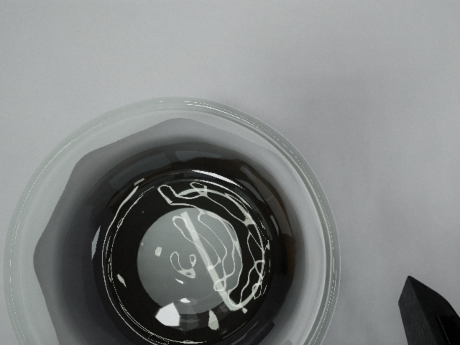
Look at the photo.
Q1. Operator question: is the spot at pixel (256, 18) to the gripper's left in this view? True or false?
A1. False.

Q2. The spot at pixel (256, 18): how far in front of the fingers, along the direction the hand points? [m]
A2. 0.102 meters.

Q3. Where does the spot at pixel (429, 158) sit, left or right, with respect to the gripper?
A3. Right.

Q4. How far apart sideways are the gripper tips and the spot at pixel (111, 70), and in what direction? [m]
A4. Left: 0.033 meters.

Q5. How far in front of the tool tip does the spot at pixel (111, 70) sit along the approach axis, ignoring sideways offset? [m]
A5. 0.087 meters.

